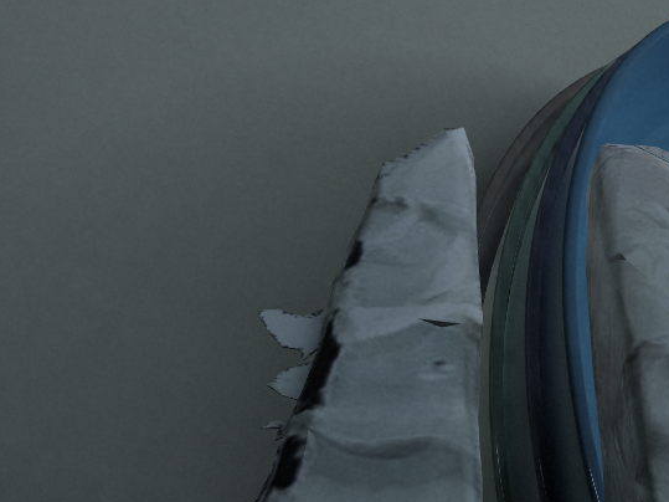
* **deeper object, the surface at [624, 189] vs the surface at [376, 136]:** surface at [376, 136]
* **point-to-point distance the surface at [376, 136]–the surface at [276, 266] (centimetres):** 3.7
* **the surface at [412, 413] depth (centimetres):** 8.8
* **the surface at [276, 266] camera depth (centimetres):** 19.8
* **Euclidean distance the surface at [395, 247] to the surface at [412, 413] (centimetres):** 2.2
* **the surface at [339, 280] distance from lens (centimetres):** 10.3
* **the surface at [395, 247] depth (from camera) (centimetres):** 10.6
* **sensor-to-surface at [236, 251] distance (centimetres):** 19.6
